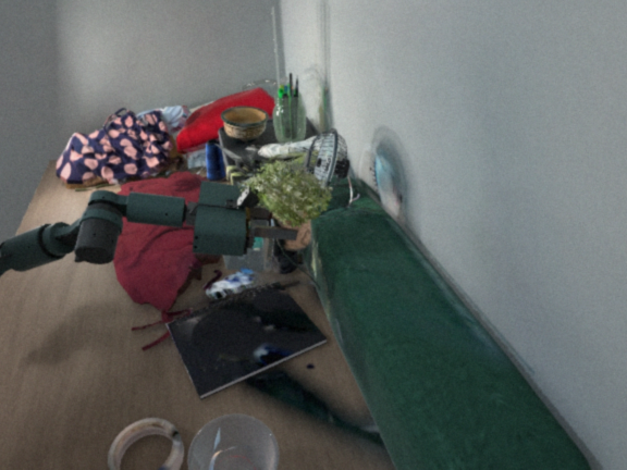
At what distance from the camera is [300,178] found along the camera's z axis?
0.736 m

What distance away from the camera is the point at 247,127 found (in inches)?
47.88

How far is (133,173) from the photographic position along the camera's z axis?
4.529 feet

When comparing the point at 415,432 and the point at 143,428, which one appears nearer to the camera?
the point at 415,432

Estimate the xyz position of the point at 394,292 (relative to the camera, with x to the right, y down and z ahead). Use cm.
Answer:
(11.6, 8.2, 70.6)

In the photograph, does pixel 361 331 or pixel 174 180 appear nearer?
pixel 361 331

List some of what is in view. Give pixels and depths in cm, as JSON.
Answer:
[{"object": "navy polka dot garment", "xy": [130, 147], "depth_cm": 139.3}, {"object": "black spiral notebook", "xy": [240, 322], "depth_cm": 88.0}, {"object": "glass jar", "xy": [284, 121], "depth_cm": 120.5}, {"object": "small potted plant", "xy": [293, 189], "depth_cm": 71.6}, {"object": "tape roll", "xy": [135, 430], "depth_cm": 68.5}, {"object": "black desk fan", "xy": [328, 153], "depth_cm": 89.6}]

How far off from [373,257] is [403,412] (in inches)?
10.93

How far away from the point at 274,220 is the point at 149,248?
1.354ft

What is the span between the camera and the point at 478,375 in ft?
1.890

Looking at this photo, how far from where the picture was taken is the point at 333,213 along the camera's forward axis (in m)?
0.906

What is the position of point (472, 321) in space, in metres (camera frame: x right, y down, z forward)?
(0.209, 0.114, 0.655)

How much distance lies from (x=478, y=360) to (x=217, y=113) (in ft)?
3.636

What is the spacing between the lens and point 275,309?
90.6cm

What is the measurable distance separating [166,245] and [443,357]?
2.142 ft

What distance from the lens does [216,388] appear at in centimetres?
75.8

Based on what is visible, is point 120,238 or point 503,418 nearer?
point 503,418

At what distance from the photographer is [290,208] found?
2.332 feet
